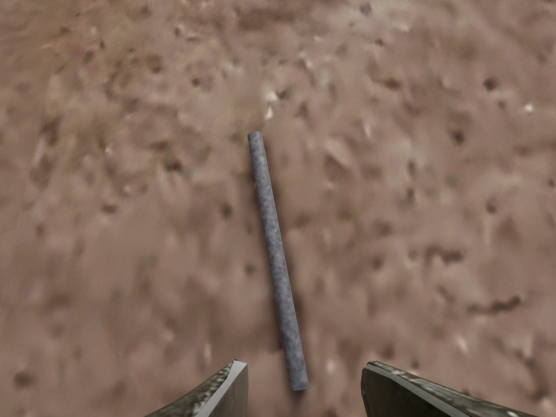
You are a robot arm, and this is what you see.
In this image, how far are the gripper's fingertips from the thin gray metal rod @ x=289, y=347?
About 6.4 centimeters.
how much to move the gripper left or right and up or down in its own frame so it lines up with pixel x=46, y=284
Left by 14.5 centimeters, then down by 2.6 centimeters.
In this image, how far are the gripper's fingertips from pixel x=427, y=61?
About 23.0 centimeters.
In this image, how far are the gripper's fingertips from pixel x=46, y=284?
About 16.4 centimeters.
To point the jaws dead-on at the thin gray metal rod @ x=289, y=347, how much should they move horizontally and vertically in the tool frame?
Left by 0.1 centimeters, then down by 4.6 centimeters.
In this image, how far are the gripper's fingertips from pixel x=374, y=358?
About 8.6 centimeters.
